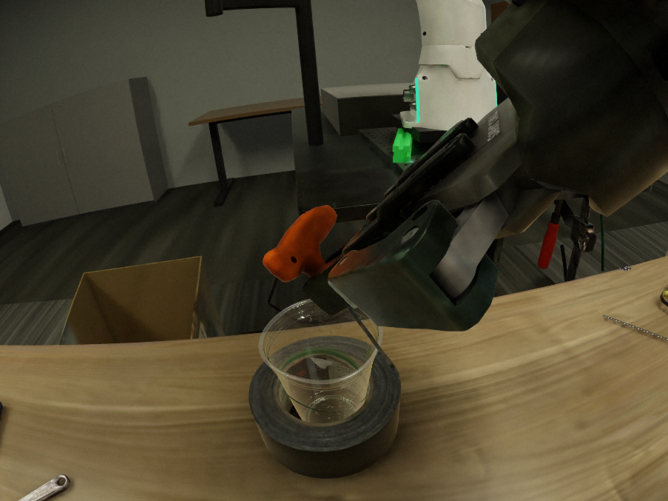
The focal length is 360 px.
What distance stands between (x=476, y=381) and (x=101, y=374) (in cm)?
42.5

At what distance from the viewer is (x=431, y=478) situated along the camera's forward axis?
246mm

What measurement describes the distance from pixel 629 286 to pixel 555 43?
532 mm

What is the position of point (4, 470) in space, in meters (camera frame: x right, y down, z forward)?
(-0.349, 0.235, 0.220)

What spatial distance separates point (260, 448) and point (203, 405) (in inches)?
3.22

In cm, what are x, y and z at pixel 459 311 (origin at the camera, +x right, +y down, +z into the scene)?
(2.9, 1.5, 8.2)

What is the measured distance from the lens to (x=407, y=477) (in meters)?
0.249

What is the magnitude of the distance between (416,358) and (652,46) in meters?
0.356

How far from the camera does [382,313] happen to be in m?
0.115

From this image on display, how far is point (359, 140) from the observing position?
0.732 metres

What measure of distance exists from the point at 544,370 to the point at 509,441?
0.332ft

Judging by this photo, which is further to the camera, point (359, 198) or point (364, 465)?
point (359, 198)

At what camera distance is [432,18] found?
0.466 metres

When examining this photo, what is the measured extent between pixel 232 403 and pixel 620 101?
368 mm

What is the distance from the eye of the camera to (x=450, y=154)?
108 mm

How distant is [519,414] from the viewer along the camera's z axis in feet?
0.936

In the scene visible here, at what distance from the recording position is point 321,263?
178 mm

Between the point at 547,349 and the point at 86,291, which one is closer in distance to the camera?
the point at 547,349

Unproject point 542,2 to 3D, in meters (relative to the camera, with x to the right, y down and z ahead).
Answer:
(0.056, -0.065, 0.070)

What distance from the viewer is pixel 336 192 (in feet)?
1.501

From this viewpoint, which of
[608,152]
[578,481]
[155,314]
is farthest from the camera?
[155,314]

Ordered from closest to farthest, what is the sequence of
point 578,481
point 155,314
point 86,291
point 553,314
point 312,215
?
1. point 312,215
2. point 578,481
3. point 553,314
4. point 86,291
5. point 155,314

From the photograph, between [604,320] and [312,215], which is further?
[604,320]
